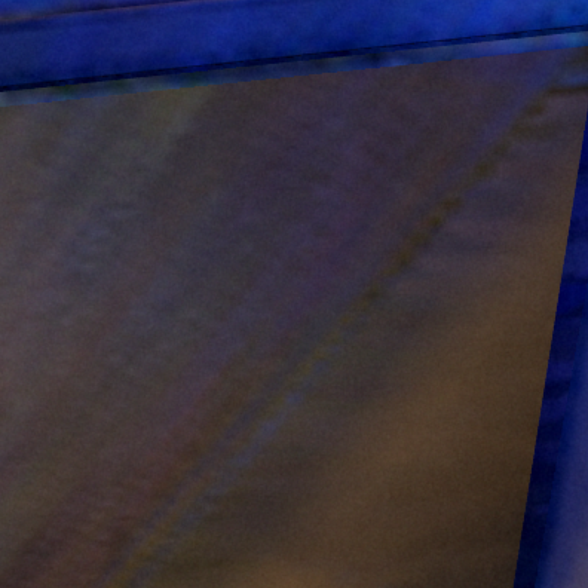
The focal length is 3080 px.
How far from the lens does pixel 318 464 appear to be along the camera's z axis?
878 mm

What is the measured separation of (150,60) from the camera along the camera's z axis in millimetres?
683

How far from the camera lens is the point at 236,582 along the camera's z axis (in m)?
0.952

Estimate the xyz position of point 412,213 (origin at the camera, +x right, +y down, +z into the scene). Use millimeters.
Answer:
(29, -20, 750)

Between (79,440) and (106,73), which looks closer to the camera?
(106,73)

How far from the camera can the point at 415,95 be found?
0.699 m

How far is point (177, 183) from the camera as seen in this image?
28.45 inches

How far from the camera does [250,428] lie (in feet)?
2.791

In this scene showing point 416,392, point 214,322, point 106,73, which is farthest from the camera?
point 416,392

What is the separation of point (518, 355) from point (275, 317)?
0.076m

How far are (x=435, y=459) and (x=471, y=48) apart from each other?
0.222 meters

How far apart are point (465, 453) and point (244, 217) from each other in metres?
0.168

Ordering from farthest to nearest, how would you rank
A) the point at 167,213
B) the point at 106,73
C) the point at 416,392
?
the point at 416,392, the point at 167,213, the point at 106,73

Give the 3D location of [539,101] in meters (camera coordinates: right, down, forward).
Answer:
(0.057, -0.044, 0.709)

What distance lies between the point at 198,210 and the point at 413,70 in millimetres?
74

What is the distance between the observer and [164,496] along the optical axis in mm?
886

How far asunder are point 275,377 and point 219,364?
0.063 feet

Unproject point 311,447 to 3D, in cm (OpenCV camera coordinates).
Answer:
(0.5, 4.3, 86.7)

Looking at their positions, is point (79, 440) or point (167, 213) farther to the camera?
point (79, 440)

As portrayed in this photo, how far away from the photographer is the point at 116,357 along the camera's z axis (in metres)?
0.801

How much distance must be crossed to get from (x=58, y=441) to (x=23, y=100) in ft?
0.593

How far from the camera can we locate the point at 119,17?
667 mm
